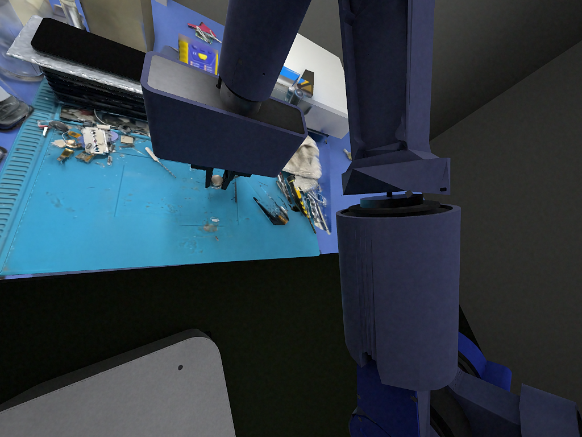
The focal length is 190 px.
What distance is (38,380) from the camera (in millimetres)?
607

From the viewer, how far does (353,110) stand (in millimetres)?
114

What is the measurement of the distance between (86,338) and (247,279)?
2.011 feet

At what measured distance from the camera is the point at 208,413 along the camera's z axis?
531mm

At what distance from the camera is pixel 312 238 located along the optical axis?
392 mm

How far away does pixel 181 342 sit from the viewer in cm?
56.0

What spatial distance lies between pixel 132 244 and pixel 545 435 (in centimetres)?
39.3

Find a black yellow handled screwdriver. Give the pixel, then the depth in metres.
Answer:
[299, 198], 0.384 metres

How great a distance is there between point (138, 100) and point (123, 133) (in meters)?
0.056

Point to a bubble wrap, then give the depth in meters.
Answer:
[24, 37], 0.225 meters

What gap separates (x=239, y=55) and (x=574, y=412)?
0.308 m

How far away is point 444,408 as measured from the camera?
142mm

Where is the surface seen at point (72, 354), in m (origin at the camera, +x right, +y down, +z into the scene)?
(-0.751, 0.468, 0.657)

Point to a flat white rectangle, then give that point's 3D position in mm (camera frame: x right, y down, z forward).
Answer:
(100,133), at (-270, -121, 272)

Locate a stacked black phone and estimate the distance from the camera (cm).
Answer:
[92, 97], 26.8 cm

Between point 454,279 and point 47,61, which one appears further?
point 47,61

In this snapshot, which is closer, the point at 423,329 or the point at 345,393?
the point at 423,329

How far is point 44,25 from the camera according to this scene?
0.233 meters

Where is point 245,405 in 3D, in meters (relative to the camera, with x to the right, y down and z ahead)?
(-0.194, 0.804, 0.822)

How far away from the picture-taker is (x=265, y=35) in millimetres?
121

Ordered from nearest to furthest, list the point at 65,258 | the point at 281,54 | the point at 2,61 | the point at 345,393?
the point at 281,54, the point at 65,258, the point at 2,61, the point at 345,393
